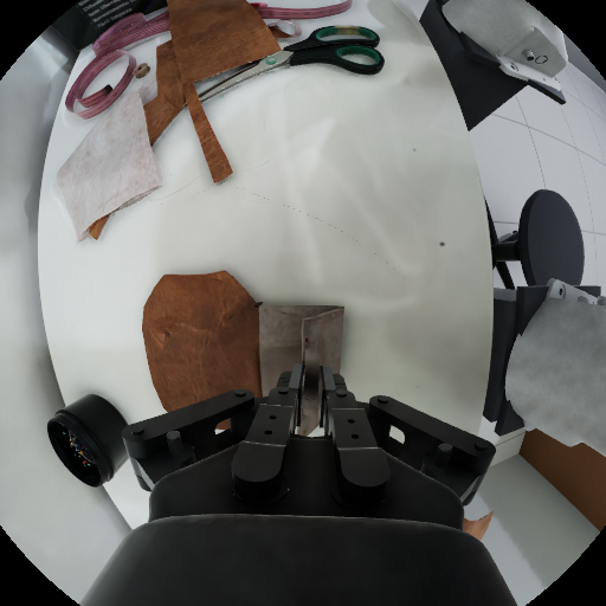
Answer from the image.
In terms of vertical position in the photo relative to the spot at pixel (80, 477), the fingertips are further up.
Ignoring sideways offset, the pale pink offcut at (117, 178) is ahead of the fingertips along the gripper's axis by 4.3 cm.
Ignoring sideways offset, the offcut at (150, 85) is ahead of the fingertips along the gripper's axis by 5.0 cm.
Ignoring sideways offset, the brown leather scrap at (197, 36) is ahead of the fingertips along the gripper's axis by 4.0 cm.
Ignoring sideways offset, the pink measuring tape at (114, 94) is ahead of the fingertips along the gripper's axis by 4.0 cm.
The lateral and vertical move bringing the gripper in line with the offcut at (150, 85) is 17.1 cm to the left and 27.7 cm up.
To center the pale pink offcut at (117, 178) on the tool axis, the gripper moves 18.2 cm to the left and 16.1 cm up.
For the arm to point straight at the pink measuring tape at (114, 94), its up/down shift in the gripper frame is 27.9 cm up.
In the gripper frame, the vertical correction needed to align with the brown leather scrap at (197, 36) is 33.6 cm up.
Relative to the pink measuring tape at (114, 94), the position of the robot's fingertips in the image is lower.
